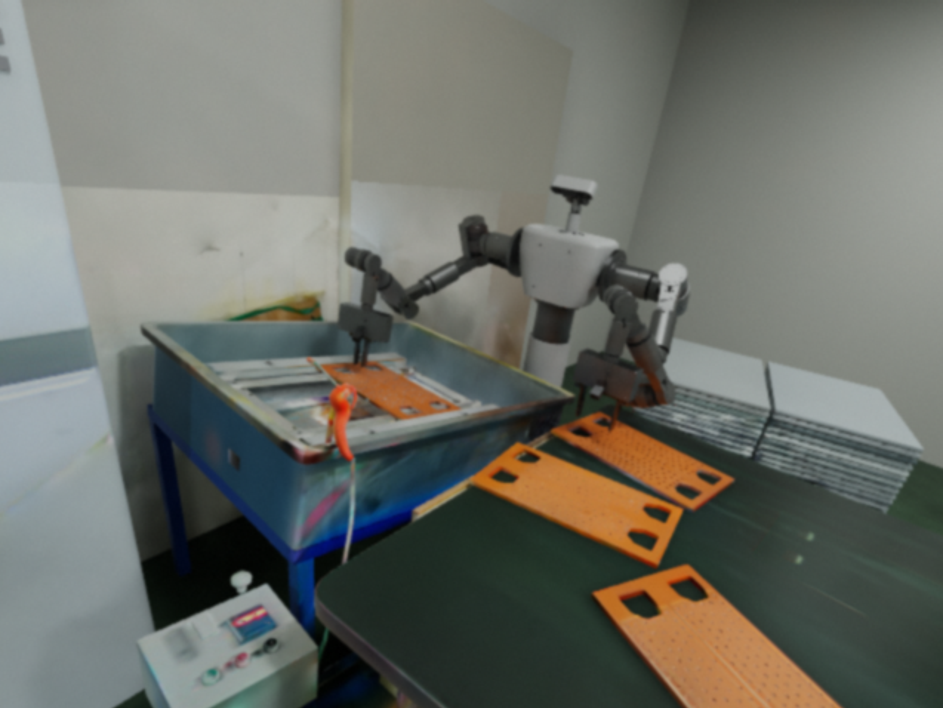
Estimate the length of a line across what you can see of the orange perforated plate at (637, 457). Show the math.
Real span ≈ 44.2 cm
Edge pixels: (568, 423), (713, 496)
Span in the image = √((713 − 568)² + (496 − 423)²) = 162 px
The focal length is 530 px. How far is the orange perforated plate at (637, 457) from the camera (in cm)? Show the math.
Distance from the camera = focal length × real span / span in the image = 530 × 44.2 / 162 = 144.6 cm
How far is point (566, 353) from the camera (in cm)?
195.9
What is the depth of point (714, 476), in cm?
141.6
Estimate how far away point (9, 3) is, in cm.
80.0
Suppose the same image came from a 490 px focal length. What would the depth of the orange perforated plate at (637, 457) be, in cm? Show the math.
Distance from the camera = focal length × real span / span in the image = 490 × 44.2 / 162 = 133.7 cm
